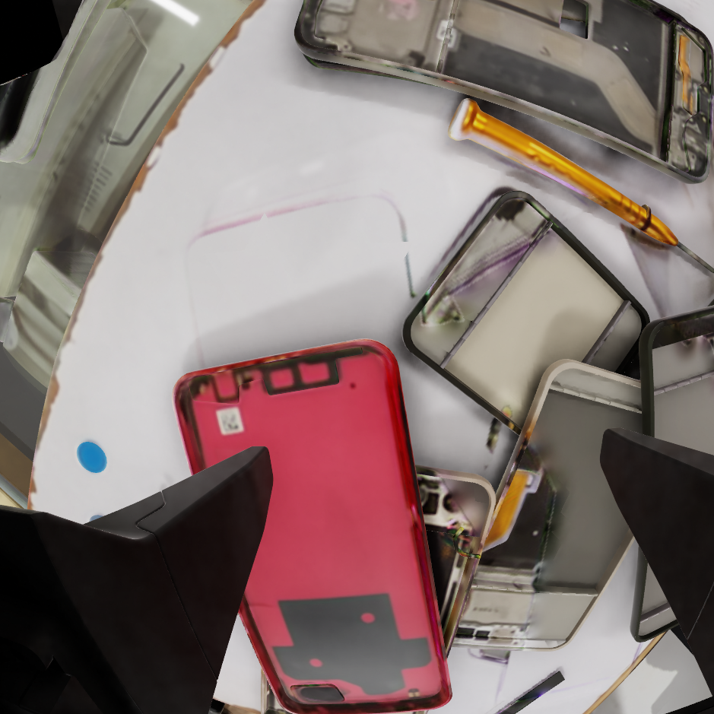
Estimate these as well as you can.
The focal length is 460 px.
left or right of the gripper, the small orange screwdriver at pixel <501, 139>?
right
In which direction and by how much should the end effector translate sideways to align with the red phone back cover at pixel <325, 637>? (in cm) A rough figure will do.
4 centimetres to the left
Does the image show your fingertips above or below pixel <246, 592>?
above
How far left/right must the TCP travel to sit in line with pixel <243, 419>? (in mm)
61 millimetres to the left
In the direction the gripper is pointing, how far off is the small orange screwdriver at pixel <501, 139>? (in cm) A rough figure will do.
5 centimetres
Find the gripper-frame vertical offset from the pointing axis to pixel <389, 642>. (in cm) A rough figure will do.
10 centimetres down
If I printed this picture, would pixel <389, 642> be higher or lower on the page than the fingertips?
lower
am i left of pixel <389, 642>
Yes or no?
no
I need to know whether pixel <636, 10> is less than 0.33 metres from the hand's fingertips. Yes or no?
yes
